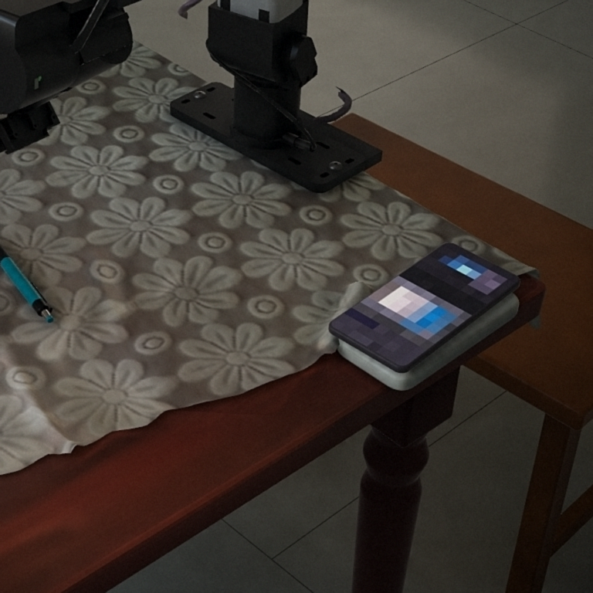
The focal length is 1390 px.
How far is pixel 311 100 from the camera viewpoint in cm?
293.6

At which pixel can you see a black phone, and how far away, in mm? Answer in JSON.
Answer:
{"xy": [405, 308], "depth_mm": 1092}

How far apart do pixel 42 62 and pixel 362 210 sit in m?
0.403

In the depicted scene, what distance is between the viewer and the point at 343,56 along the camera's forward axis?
10.175 feet

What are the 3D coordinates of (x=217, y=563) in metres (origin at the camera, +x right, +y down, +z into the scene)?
(-0.109, 0.367, 1.907)

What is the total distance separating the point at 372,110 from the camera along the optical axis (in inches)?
114.85

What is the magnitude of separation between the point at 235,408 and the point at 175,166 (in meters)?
0.332

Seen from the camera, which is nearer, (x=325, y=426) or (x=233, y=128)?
(x=325, y=426)

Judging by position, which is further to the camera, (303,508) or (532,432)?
(532,432)

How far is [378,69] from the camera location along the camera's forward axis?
3065 millimetres

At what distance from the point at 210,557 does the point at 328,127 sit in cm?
78.8

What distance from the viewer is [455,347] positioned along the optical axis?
42.19 inches

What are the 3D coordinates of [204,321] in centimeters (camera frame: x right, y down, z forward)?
(-7.3, 2.0, 110.1)

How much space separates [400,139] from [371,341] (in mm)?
939

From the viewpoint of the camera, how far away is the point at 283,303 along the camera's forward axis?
44.35 inches

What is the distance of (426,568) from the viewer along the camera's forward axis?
6.303 ft

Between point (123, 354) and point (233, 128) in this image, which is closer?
point (123, 354)

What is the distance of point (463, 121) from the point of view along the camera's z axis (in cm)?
290.3

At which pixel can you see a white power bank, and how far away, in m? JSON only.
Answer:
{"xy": [505, 309], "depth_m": 1.111}
